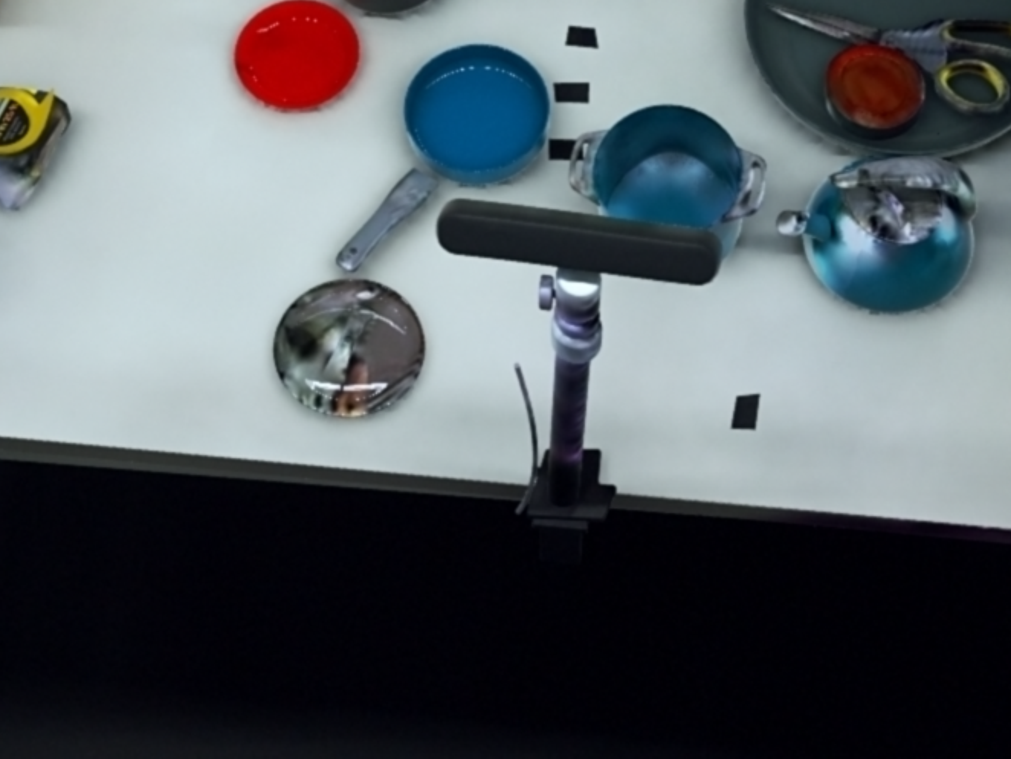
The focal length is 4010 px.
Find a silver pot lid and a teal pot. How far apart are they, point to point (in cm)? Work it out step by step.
Silver pot lid: at (318, 362), depth ≈ 300.8 cm
Teal pot: at (625, 179), depth ≈ 307.1 cm
Gap in the image plane ≈ 27.2 cm
Depth gap = 307.1 - 300.8 = 6.3 cm
Total distance = √(gap in the image plane² + depth gap²) = √(27.2² + 6.3²) = 27.9 cm
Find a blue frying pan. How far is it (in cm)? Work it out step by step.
Location: (506, 113)
Edges: (405, 114), (549, 114)
Apparent size = 549 - 405 = 144 px
Physical size ≈ 11.2 cm
Depth = focal length · physical size / apparent size = 4010 · 11.2 / 144 = 311.9 cm
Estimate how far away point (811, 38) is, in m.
3.111
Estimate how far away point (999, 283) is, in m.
3.005
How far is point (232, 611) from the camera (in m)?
3.753
